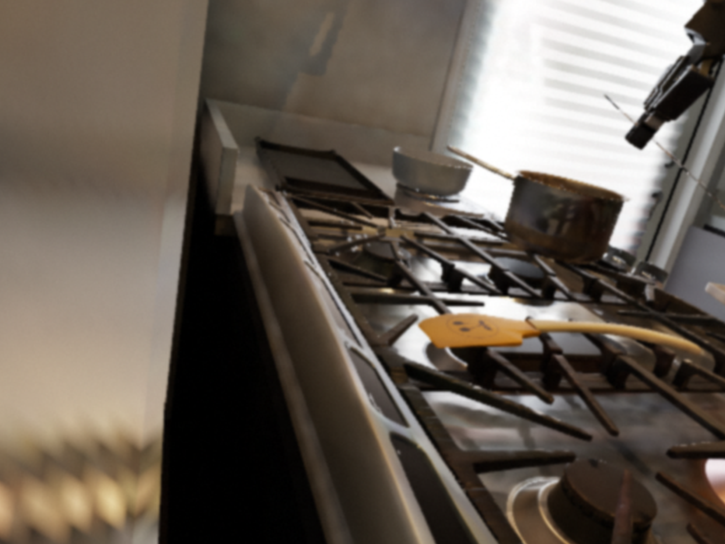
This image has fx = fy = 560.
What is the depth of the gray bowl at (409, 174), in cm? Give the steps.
Actual span ~ 16.2 cm
Opposite edges: (392, 163), (468, 182)
Span in the image = sqrt((468 - 392)**2 + (182 - 163)**2) = 78 px
Distance from the camera = focal length * actual span / span in the image = 560 * 16.2 / 78 = 116.3 cm
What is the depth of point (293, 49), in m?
1.499
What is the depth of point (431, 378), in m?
0.425
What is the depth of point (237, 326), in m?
0.742
